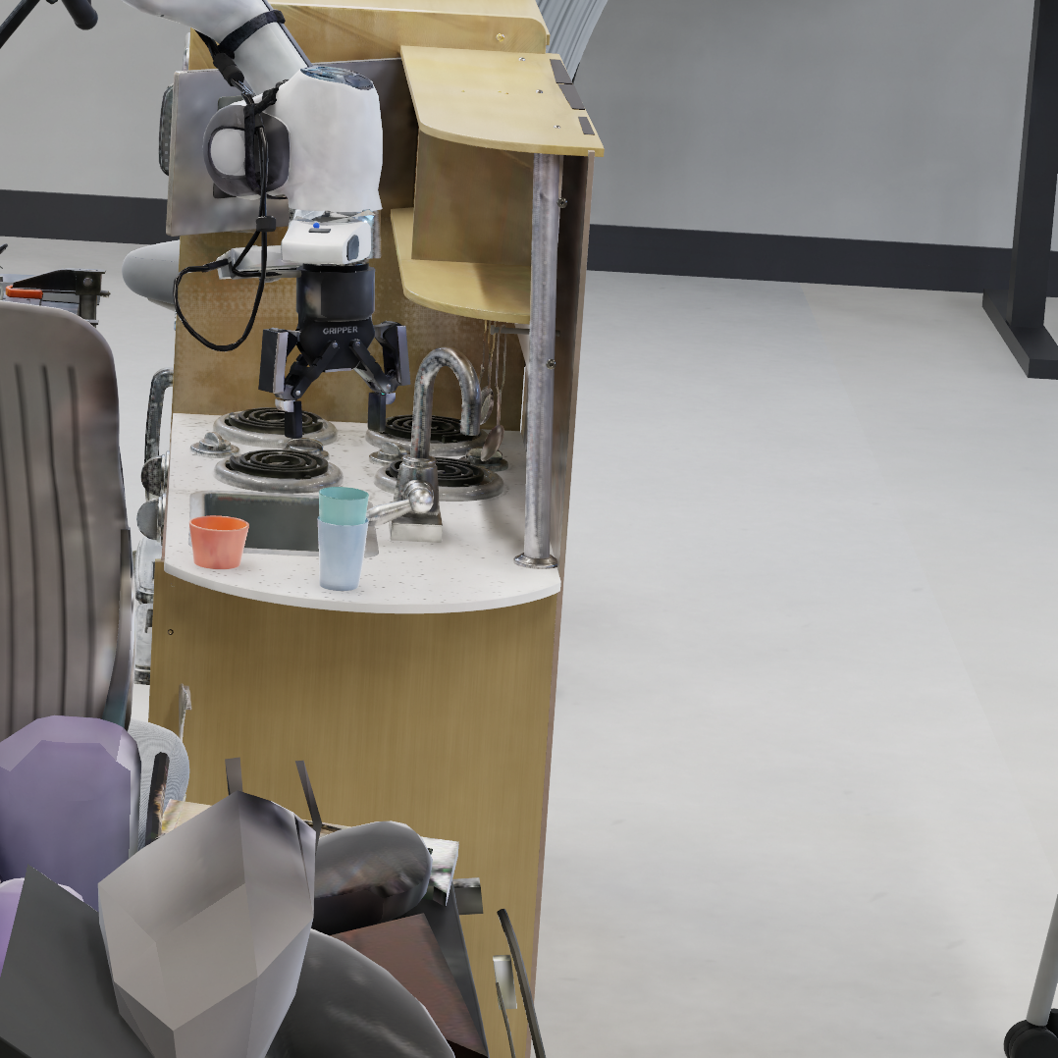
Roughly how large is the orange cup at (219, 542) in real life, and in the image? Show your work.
Actual size ≈ 5.1 cm
Edge pixels: (191, 542), (245, 542)
Size in the image = 245 - 191 = 54 px
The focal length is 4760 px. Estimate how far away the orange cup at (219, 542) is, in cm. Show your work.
Distance = focal length * actual size / size in the image = 4760 * 5.1 / 54 = 449.6 cm
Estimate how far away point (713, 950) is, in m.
5.292
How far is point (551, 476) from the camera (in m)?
4.648
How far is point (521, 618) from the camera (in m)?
4.653
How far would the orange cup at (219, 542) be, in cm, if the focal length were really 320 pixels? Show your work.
Distance = focal length * actual size / size in the image = 320 * 5.1 / 54 = 30.2 cm
